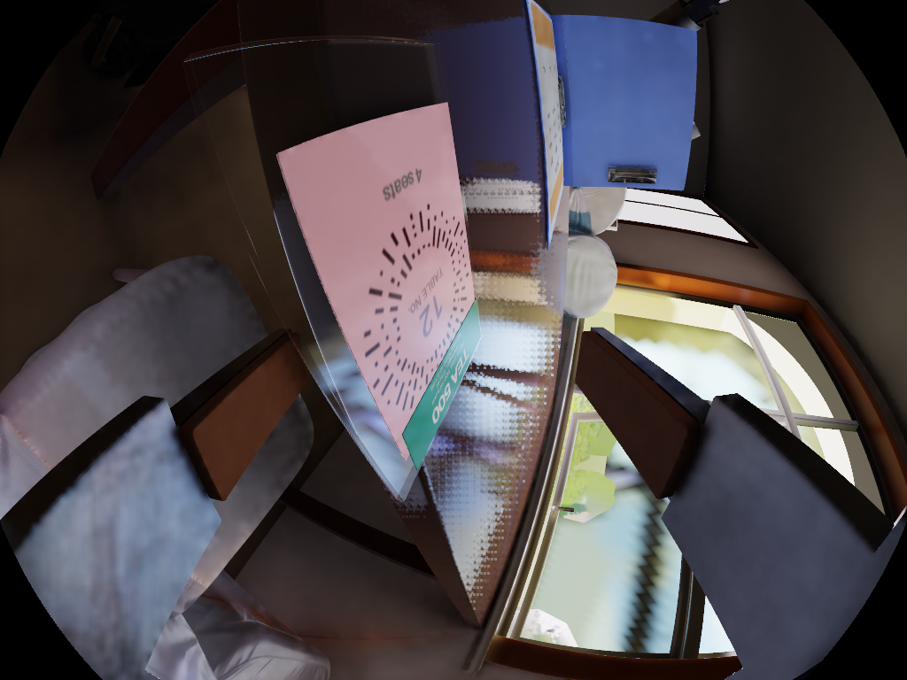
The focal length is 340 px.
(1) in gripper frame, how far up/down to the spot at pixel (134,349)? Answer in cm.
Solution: Down 5.2 cm
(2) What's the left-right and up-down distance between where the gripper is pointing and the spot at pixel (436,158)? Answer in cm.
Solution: Left 0.2 cm, up 5.7 cm
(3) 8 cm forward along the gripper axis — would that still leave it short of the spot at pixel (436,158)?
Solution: No
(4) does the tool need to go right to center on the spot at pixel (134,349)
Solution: No
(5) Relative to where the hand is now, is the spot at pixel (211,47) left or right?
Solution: Left
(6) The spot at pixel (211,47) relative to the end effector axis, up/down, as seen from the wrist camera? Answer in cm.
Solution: Up 18.6 cm
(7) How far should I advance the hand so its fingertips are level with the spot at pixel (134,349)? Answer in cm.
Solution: ~13.9 cm
